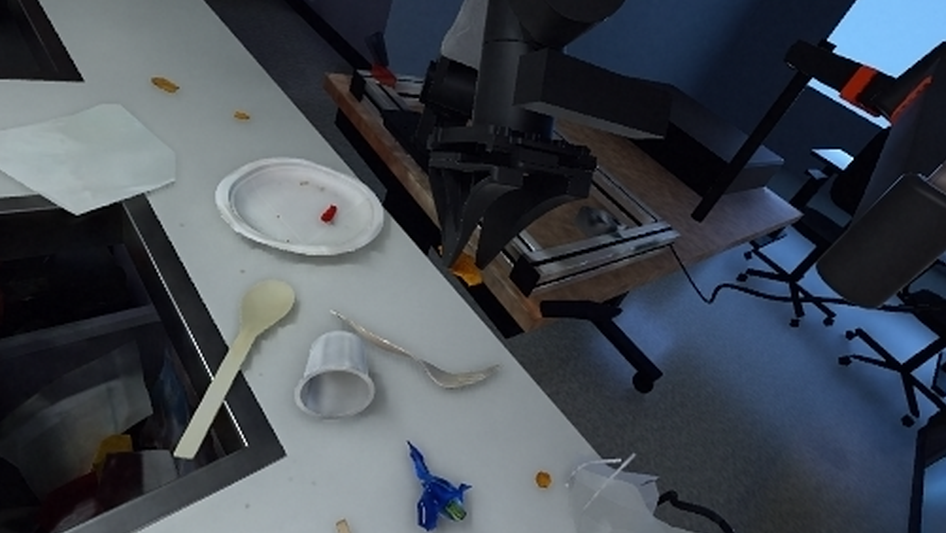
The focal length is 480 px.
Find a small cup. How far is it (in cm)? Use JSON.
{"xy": [348, 390], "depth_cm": 35.5}
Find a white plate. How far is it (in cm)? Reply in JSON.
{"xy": [304, 188], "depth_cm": 51.4}
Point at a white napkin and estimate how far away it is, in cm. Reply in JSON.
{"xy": [78, 155], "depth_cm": 42.2}
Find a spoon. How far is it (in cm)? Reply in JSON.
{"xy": [267, 305], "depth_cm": 38.6}
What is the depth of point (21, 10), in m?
0.560
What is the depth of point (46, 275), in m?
0.684
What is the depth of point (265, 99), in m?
0.619
